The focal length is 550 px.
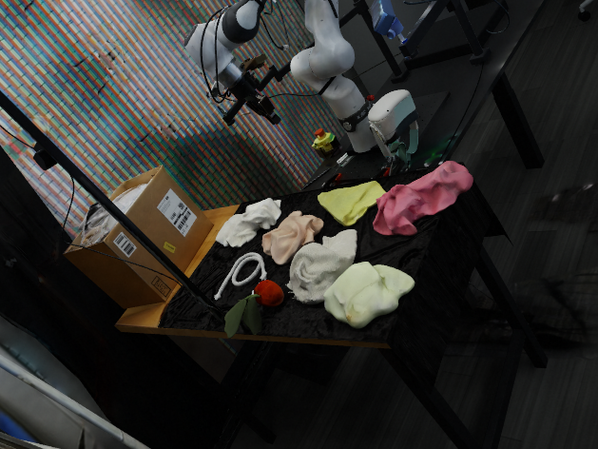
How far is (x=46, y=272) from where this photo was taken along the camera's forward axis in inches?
79.40

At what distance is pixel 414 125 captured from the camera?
1807mm

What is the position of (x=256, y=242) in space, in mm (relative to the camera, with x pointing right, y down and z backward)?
(-144, 59, -1840)

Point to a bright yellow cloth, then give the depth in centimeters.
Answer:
[346, 205], 160.6 centimeters

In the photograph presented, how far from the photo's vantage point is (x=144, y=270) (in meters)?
1.854

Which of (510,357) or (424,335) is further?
(510,357)

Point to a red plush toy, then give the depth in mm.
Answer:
(272,298), 1462 mm

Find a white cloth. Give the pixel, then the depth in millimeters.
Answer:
(316, 262), 1420 millimeters

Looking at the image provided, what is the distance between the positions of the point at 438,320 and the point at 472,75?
3.565 feet

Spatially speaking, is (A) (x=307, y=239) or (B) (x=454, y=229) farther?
(A) (x=307, y=239)

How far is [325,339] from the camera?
4.217 ft

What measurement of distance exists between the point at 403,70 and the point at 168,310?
4.555ft

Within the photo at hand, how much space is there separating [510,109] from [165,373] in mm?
1948

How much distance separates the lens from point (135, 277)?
1.846 m

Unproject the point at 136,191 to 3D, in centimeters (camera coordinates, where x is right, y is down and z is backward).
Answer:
(-58.2, -11.7, -196.0)

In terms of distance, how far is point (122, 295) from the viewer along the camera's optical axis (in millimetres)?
1977

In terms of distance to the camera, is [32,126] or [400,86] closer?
[32,126]

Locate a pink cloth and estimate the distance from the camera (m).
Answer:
(441, 182), 1.384 m

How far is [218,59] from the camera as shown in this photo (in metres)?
1.536

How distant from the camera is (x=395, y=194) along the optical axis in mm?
1419

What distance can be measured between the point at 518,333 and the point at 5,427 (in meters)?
1.827

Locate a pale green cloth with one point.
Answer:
(379, 283)
